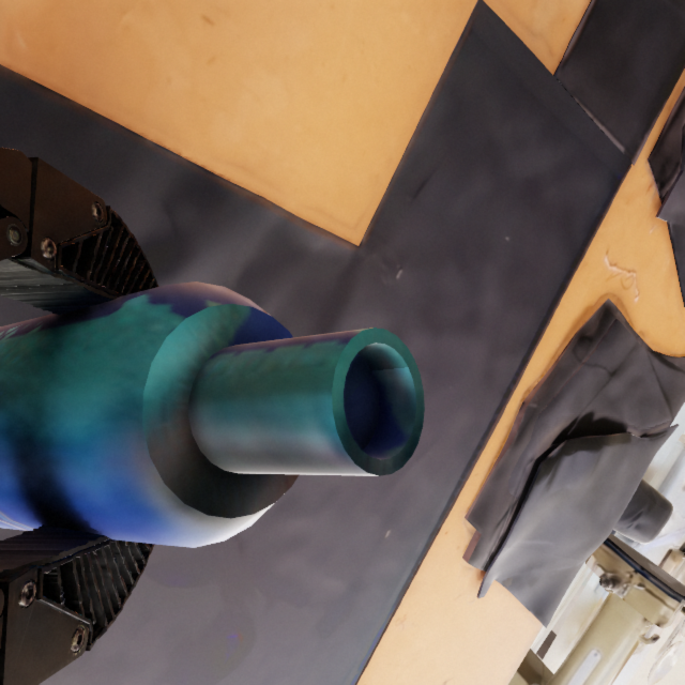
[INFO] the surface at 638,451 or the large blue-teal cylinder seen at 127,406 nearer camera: the large blue-teal cylinder seen at 127,406
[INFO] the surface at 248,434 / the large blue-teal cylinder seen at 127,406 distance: 29 mm
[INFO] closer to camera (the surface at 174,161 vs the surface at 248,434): the surface at 248,434
